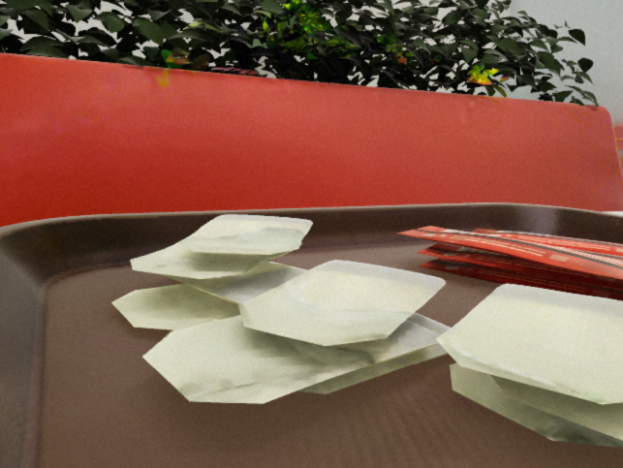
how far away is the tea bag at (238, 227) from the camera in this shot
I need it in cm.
Its depth is about 17.3 centimetres.
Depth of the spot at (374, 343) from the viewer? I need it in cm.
It's 11.0 centimetres away.
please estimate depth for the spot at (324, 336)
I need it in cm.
The spot at (324, 336) sits about 10.0 centimetres away.
